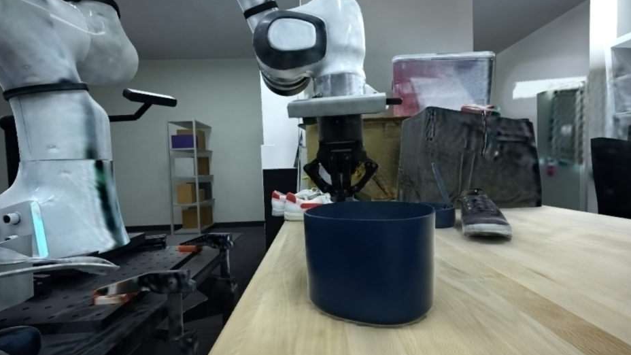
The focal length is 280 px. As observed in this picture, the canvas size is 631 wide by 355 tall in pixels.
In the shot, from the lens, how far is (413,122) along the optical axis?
94.8 centimetres

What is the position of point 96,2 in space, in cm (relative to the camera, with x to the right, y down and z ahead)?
(-34.3, -27.6, 45.7)

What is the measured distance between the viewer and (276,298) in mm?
309

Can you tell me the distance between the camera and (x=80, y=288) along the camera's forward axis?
39.1 centimetres

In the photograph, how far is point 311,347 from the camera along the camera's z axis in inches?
8.70

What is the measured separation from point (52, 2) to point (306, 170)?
1.367 feet

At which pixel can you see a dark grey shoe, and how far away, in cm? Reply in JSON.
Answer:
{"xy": [481, 213], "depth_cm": 53.8}

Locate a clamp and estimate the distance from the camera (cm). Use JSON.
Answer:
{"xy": [218, 298], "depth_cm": 54.7}

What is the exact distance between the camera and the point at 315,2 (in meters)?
0.434

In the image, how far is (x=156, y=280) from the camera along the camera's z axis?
34.9 cm

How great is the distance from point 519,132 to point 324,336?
88.9 centimetres

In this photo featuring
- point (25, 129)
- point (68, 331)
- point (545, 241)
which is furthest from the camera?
point (545, 241)

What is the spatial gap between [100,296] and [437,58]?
4.464 feet

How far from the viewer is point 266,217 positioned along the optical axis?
7.715ft

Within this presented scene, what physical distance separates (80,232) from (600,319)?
2.030 ft

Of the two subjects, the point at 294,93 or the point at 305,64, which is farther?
the point at 294,93

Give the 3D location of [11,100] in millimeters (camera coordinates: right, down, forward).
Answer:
(-421, -106, 404)

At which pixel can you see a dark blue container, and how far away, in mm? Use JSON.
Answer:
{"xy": [382, 284], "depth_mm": 240}

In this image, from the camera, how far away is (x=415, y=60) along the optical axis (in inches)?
48.46

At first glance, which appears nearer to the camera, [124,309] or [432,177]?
[124,309]
